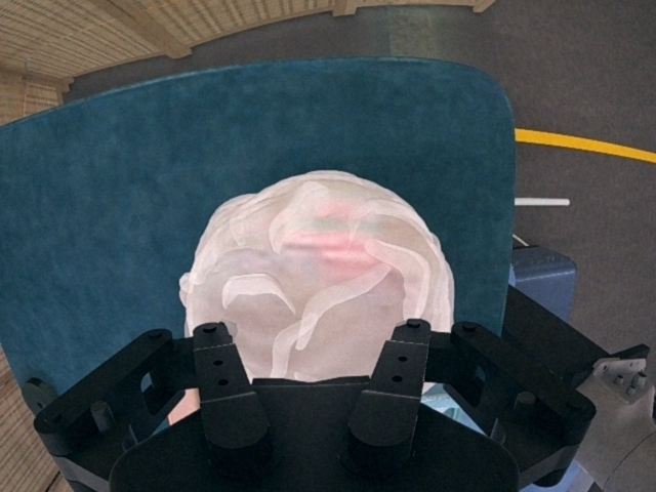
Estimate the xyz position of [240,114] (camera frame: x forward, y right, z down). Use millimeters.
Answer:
(281, -79, -119)

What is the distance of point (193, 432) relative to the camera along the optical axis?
0.06 m

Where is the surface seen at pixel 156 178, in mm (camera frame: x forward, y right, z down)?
(290, -165, -64)

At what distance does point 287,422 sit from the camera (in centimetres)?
6.6

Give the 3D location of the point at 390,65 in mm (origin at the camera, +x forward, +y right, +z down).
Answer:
(276, 57, -167)

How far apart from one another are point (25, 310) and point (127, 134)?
0.29m

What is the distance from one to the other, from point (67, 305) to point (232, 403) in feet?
1.29

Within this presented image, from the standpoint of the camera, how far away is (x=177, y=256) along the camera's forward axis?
1.015 ft

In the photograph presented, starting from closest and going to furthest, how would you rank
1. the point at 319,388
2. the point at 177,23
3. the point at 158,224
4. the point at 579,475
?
the point at 319,388, the point at 158,224, the point at 579,475, the point at 177,23

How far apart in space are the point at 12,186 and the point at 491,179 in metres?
0.55

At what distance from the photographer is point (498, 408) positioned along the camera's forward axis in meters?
0.08

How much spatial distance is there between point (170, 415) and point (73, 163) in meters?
0.30

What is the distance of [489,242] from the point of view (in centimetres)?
32.0

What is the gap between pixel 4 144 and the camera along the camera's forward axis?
0.866 ft

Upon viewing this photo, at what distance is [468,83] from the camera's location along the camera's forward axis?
282 mm

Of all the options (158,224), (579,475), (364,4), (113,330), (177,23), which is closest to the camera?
(158,224)

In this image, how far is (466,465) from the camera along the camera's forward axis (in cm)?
5.0

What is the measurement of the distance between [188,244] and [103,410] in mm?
262

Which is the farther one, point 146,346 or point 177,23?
point 177,23

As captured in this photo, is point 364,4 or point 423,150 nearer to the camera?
point 423,150

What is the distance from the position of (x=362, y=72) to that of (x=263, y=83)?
9.0 cm

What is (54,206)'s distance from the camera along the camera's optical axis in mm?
288

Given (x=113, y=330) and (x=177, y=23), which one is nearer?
(x=113, y=330)
